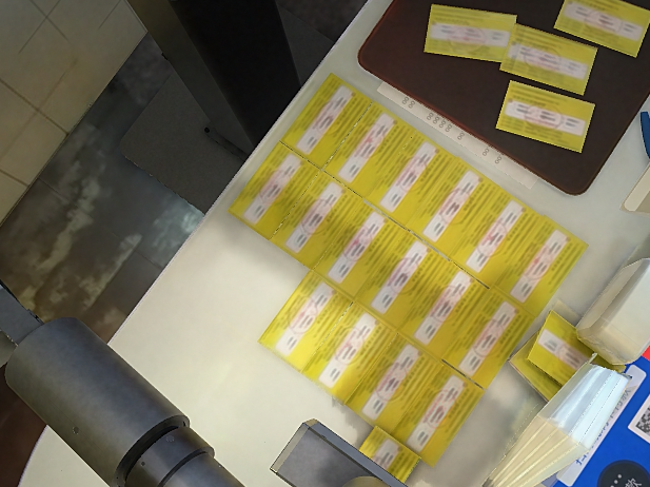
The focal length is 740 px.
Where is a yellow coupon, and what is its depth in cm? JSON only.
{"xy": [375, 239], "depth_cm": 75.4}
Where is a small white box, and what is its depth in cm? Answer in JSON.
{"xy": [635, 310], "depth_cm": 64.9}
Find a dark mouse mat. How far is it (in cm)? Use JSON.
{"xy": [420, 72], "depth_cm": 77.4}
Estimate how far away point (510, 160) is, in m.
0.76
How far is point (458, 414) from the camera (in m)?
0.73
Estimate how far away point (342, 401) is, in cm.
73.6
